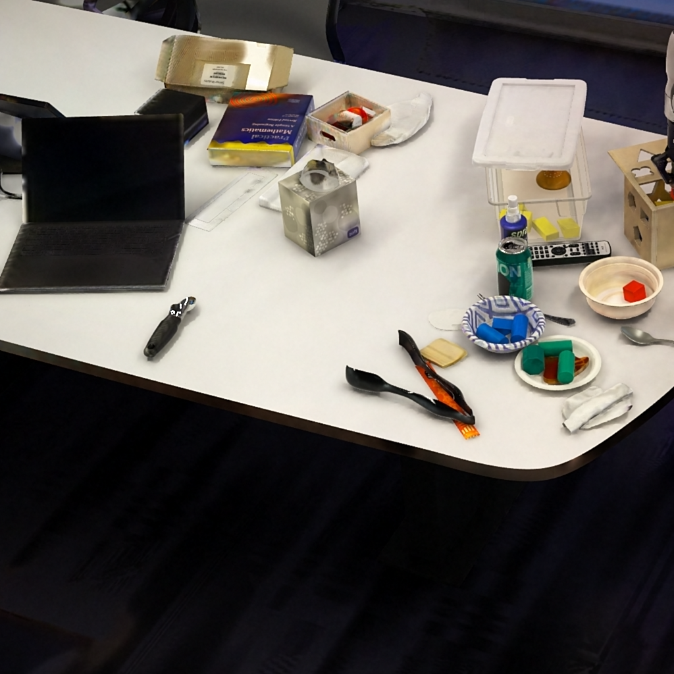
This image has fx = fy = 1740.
Measured in 3D, the distance from the tissue box seen at (x=318, y=225) to the surface at (x=662, y=225) is 0.66 meters.
Measured in 3D, the distance from the white bin lid seen at (x=551, y=110) to the white plastic bag seen at (x=415, y=111) is 0.36 meters.
Measured in 3D, the distance from the surface at (x=429, y=443) to the white bowl seen at (x=613, y=273) is 0.55 meters.
Measured in 3D, the distance from the surface at (x=201, y=209) to the black laptop seen at (x=131, y=233) is 0.17 meters.
